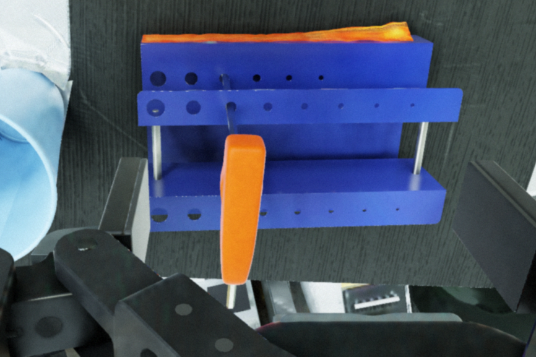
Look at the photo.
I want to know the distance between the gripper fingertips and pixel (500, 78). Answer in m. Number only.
0.31

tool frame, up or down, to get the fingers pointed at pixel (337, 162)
down

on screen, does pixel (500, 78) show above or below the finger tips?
above

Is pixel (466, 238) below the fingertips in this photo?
yes

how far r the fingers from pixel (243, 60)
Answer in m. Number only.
0.20

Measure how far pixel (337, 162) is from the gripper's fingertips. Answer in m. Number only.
0.23

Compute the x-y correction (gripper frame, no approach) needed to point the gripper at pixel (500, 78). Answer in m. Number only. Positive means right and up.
0.19, -0.04

